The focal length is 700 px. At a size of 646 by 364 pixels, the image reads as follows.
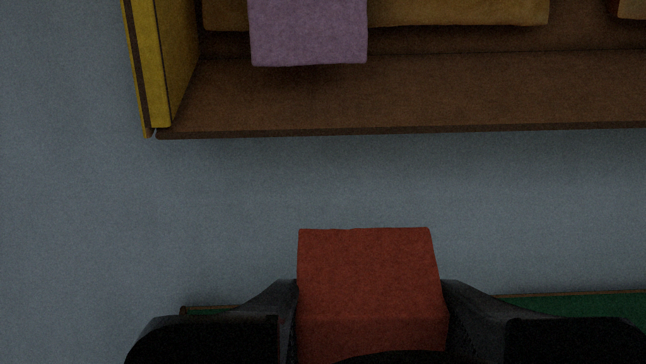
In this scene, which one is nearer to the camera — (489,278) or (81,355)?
(489,278)

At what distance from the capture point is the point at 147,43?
19.2 cm

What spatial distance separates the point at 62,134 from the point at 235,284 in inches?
3.86

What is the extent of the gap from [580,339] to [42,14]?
0.700ft

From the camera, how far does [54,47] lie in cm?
25.3

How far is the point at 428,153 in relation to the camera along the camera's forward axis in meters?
0.279

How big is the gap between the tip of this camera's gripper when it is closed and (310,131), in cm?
5.9

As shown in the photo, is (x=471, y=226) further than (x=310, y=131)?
Yes

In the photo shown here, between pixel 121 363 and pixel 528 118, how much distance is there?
0.230 metres

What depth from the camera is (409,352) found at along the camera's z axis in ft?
0.300

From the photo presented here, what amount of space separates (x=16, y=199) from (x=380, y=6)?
169 mm

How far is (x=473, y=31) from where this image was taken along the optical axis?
249mm

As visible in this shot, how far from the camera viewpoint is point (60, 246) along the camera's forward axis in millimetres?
300

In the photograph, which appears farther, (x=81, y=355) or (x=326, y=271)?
(x=81, y=355)

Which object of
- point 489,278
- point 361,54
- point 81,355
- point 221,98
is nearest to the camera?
point 361,54

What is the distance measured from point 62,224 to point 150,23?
0.448ft

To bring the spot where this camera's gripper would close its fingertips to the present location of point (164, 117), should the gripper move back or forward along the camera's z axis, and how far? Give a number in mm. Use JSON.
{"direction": "forward", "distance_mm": 22}

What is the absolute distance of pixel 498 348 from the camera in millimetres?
115

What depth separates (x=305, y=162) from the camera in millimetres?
280

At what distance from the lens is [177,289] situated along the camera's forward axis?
0.313m

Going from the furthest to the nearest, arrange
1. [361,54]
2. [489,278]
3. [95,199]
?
[489,278]
[95,199]
[361,54]

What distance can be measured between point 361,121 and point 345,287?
64mm

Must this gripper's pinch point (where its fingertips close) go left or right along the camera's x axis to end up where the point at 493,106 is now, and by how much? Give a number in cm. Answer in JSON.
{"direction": "right", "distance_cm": 4.2}

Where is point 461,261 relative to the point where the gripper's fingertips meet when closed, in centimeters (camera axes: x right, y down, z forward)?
(5.0, -0.1, 12.6)

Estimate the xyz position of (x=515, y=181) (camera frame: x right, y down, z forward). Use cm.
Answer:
(7.9, 0.0, 28.6)

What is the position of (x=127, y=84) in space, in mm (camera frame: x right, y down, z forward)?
(-73, -37, 261)

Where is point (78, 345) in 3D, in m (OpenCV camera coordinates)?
(-0.116, 0.077, 0.330)
